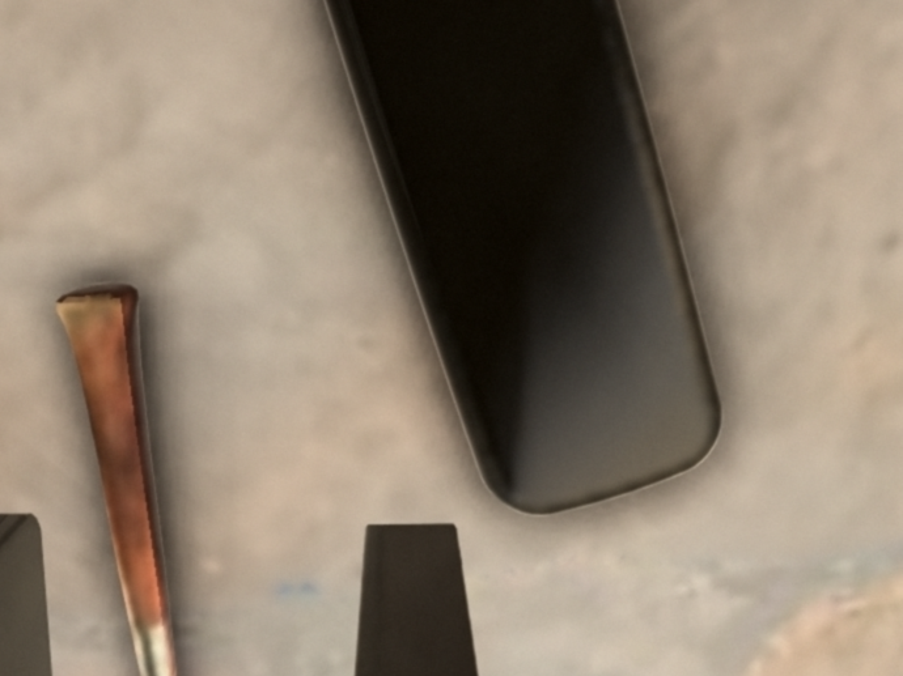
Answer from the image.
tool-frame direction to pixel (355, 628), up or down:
down
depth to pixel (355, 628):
19.5 cm
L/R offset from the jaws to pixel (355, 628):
right by 0.6 cm
